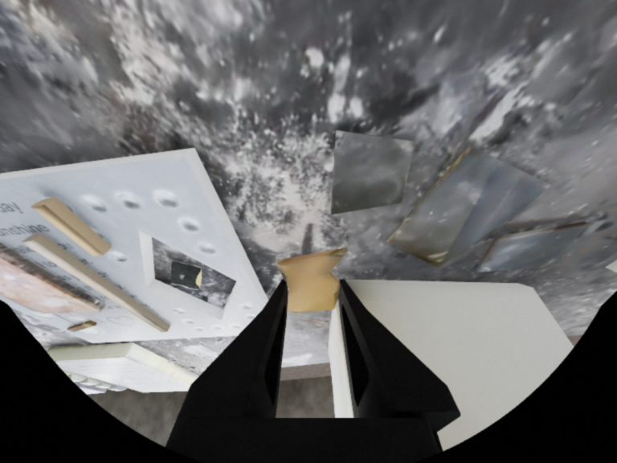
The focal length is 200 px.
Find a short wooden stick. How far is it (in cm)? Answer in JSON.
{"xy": [73, 231], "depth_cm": 13.1}
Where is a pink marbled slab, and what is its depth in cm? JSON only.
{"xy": [48, 296], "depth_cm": 18.7}
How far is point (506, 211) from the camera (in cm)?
14.3
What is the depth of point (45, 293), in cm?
18.5
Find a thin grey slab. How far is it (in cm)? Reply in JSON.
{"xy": [471, 189], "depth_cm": 13.1}
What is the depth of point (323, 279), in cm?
12.4
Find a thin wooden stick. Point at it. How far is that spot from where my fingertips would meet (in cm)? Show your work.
Where the fingertips would meet: pixel (313, 285), depth ≈ 13.4 cm
Thin wooden stick: pixel (49, 250), depth ≈ 14.7 cm
Ahead = object depth - fingertip depth = 14.7 - 13.4 = 1.3 cm
Right of the fingertips ≈ -19.7 cm
Down from the fingertips ≈ -2.2 cm
Straight-line distance = √(ahead² + right² + down²) = √(1.3² + (-19.7)² + (-2.2)²) = 19.9 cm
